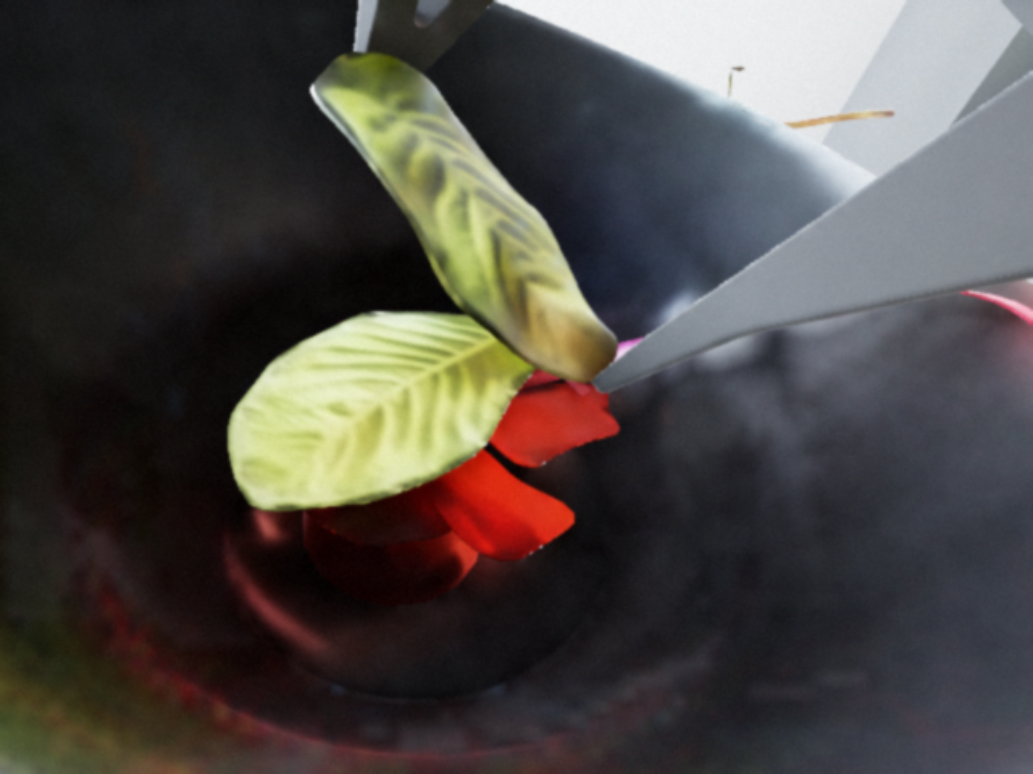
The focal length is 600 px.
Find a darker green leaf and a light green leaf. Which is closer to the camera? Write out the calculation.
Darker green leaf: pixel (478, 239), depth ~ 10.8 cm
Light green leaf: pixel (418, 382), depth ~ 15.7 cm
Depths: 10.8 < 15.7
Closer to the camera: darker green leaf
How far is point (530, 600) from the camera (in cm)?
16.4
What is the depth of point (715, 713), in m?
0.094
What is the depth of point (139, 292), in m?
0.140
